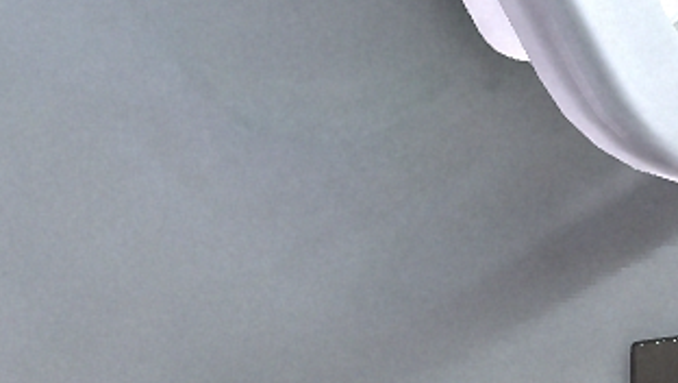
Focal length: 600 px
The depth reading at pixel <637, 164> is 0.071 meters.
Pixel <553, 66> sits 0.066 meters from the camera.
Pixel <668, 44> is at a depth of 0.065 meters.
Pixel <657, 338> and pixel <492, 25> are 0.080 meters apart.
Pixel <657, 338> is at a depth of 0.141 meters.
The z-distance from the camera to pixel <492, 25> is 0.111 meters.
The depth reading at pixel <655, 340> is 0.140 meters.
